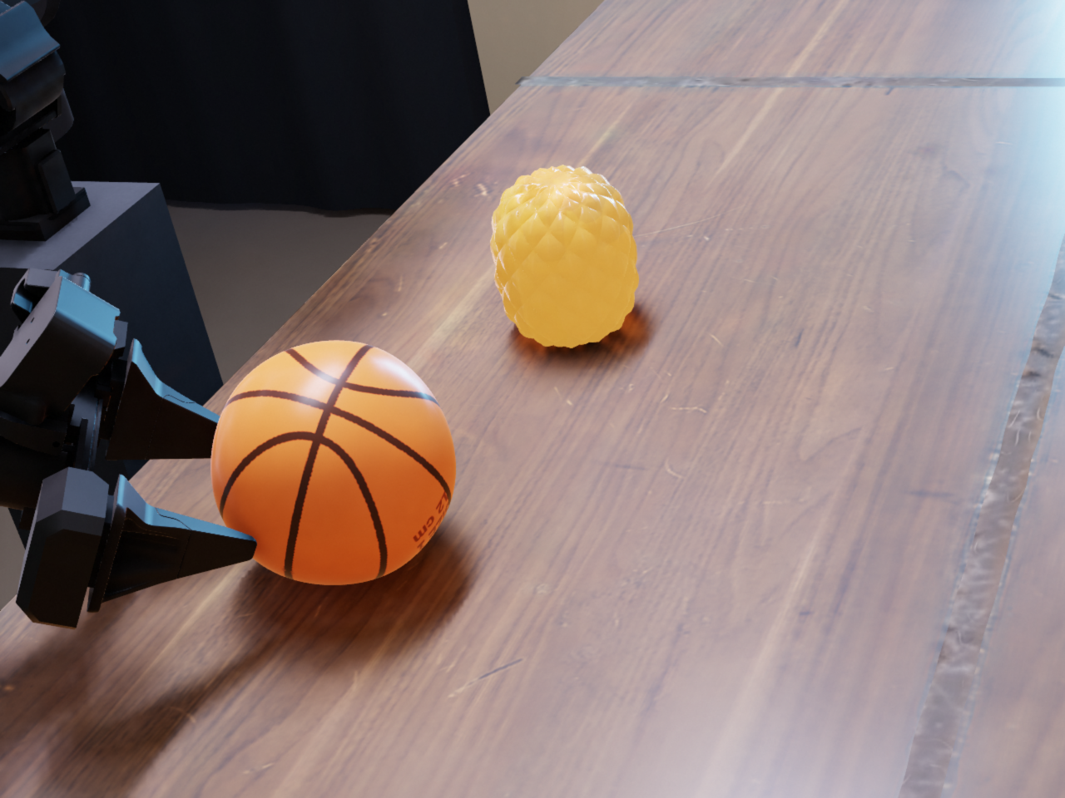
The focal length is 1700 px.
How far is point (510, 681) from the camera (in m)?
0.76
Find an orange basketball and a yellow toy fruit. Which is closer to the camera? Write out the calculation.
Orange basketball: pixel (354, 428), depth ≈ 77.4 cm
Yellow toy fruit: pixel (558, 295), depth ≈ 96.6 cm
Comparison: 77.4 < 96.6
Closer to the camera: orange basketball
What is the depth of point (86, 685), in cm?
80.8
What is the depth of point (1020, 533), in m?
0.78
